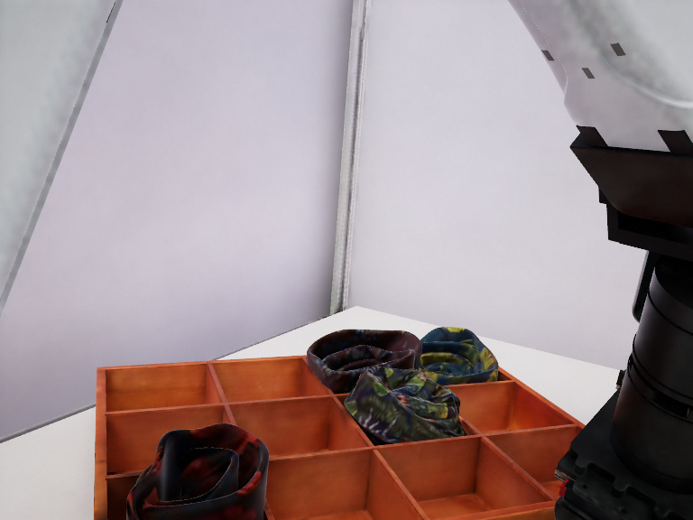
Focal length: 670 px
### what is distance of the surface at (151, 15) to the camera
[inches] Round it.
25 inches

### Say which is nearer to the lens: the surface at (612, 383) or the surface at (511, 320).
The surface at (612, 383)

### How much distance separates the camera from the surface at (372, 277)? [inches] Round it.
38 inches

